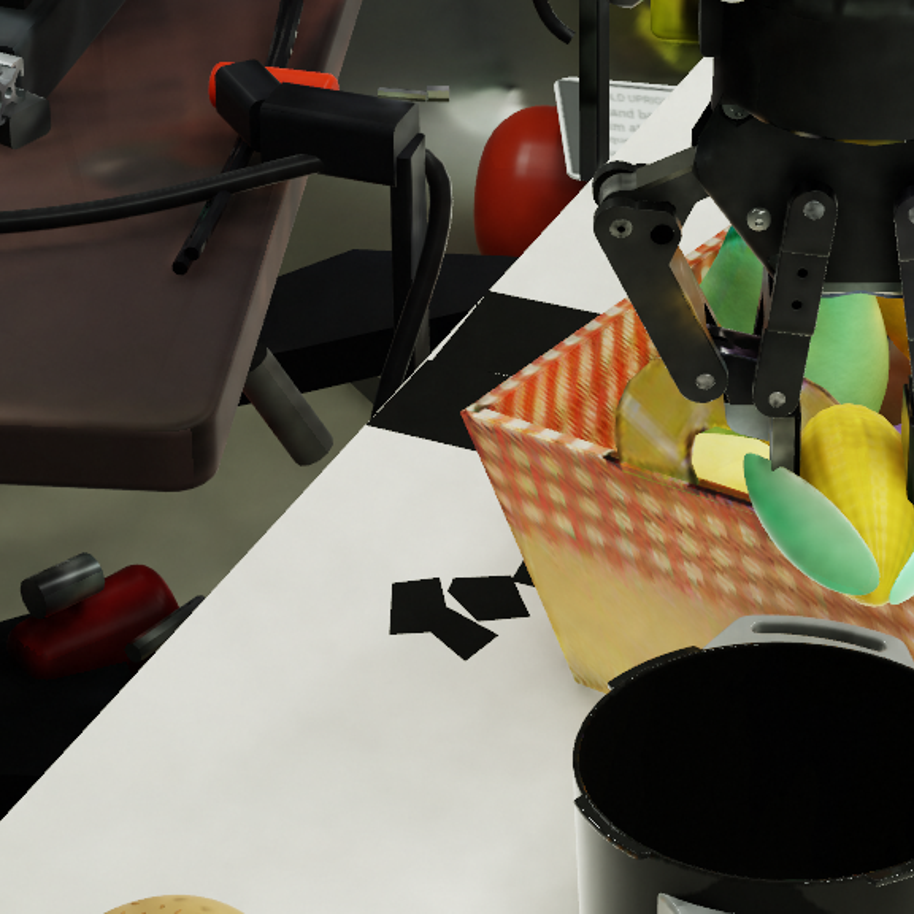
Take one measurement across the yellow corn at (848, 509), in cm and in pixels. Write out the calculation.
Actual size ≈ 3.9 cm
Opposite edges: (787, 557), (904, 466)
Size in pixels = √((904 - 787)² + (557 - 466)²) = 148 px
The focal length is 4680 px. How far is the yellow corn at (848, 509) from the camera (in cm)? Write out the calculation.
Distance from the camera = focal length · actual size / size in pixels = 4680 · 3.9 / 148 = 123.3 cm
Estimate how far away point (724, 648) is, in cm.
126.8
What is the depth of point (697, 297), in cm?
117.4
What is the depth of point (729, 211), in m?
1.148
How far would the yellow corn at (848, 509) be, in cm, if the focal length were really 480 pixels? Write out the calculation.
Distance from the camera = focal length · actual size / size in pixels = 480 · 3.9 / 148 = 12.6 cm
